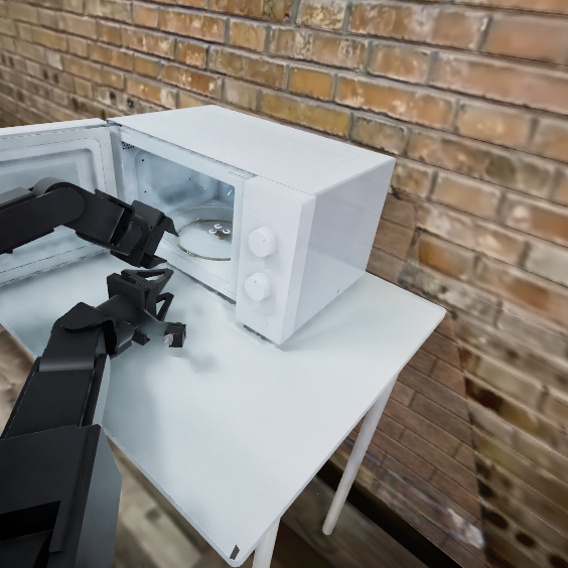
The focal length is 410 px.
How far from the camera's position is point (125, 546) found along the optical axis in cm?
105.9

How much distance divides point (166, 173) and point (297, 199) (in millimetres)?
477

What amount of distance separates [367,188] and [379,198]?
7.5 cm

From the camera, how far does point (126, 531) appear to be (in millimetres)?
1090

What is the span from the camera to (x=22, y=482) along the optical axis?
1.002 ft

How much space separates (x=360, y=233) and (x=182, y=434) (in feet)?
1.45

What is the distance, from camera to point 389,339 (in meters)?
0.72

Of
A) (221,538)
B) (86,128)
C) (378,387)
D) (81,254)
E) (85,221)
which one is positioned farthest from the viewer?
(81,254)

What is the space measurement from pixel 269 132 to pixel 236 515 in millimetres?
625

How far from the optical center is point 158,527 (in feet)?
3.64

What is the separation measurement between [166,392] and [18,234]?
0.28m

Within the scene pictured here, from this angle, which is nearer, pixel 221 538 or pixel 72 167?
pixel 221 538

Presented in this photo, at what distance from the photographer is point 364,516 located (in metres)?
1.21

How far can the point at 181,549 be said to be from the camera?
1.07 metres

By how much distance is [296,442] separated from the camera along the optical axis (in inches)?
20.60

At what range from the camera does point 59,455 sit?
1.068ft

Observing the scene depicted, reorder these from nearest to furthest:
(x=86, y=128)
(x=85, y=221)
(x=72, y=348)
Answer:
(x=72, y=348) → (x=85, y=221) → (x=86, y=128)

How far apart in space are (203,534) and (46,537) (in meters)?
0.20

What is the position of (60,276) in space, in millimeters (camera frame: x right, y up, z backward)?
(-417, 14, -752)

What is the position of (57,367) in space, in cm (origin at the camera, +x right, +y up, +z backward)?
(-25.7, -9.4, -45.5)

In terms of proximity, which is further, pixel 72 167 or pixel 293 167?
pixel 72 167

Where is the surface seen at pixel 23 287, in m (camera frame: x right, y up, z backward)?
(-0.463, -0.006, -0.712)

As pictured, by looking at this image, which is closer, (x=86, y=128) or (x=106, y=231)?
(x=106, y=231)
